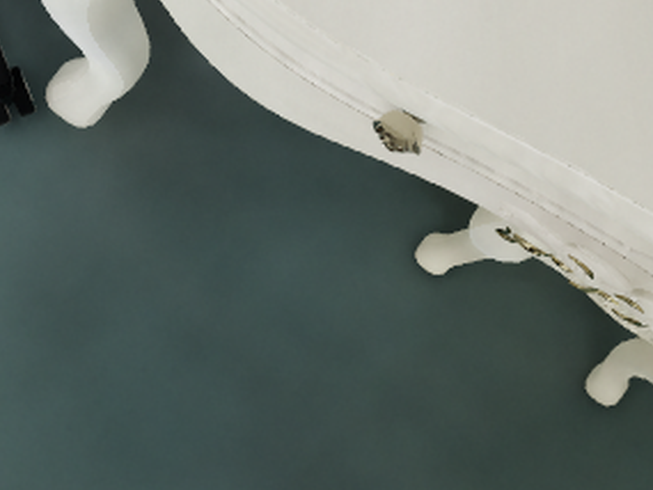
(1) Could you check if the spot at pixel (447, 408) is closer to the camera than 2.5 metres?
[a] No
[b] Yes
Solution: b
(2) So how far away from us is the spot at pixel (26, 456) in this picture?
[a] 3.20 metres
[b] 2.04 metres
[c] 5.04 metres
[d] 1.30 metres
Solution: d
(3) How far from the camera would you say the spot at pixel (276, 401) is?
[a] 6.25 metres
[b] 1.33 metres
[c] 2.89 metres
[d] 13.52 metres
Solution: b
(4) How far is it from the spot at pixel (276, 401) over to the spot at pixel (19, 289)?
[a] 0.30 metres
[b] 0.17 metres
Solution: a
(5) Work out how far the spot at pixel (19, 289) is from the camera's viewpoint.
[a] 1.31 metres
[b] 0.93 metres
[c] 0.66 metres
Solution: a
